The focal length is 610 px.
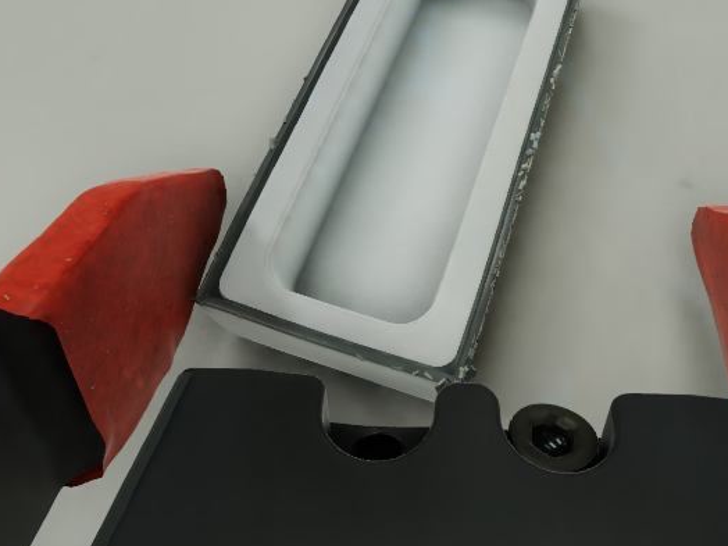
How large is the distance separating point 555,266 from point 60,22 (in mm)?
137

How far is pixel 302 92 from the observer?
0.117m

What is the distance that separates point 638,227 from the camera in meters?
0.125

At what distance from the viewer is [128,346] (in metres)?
0.089

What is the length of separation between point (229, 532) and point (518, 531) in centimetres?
1.4

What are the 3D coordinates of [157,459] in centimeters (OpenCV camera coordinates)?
(-1.0, 0.9, 3.4)

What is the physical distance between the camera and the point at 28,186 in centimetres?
14.4

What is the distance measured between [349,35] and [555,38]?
42 mm

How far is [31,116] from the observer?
150 mm

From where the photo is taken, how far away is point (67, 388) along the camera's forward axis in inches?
3.19

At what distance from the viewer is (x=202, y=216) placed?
0.109 meters

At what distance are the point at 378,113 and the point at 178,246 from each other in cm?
5.7

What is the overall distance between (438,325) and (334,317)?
0.017 meters

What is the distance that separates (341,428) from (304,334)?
6.2cm

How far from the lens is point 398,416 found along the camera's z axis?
0.389 feet

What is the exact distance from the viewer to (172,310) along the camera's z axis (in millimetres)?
101

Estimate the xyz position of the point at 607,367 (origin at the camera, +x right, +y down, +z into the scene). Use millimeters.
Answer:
(48, 18, 117)

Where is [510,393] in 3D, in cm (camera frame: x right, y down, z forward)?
(2.9, 2.3, 11.7)
